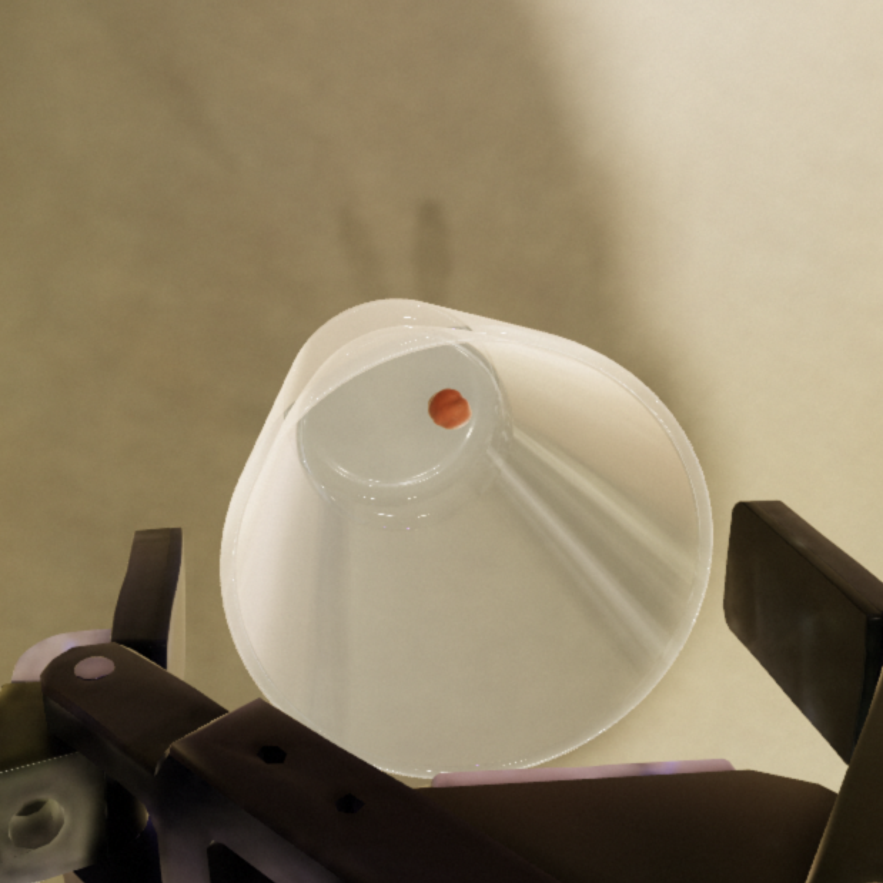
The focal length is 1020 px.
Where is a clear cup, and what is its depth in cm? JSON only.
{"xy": [404, 539], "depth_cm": 22.0}
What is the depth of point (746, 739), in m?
0.266
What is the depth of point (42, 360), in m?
0.229
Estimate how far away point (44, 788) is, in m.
0.108
